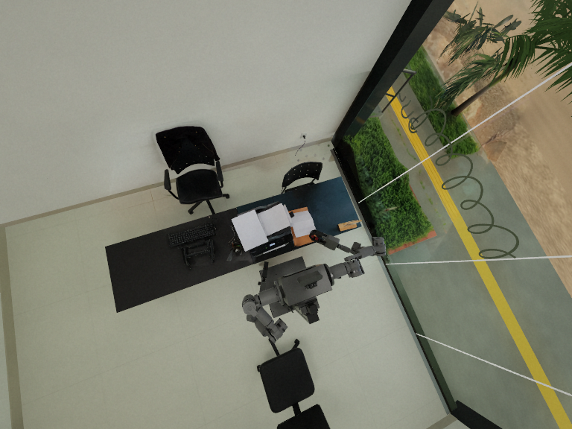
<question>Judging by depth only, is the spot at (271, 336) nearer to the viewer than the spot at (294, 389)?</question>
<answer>yep</answer>
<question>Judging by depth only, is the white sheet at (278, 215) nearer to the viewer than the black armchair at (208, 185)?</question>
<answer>yep</answer>
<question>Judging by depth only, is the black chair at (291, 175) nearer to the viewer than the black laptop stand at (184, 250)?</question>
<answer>nope</answer>
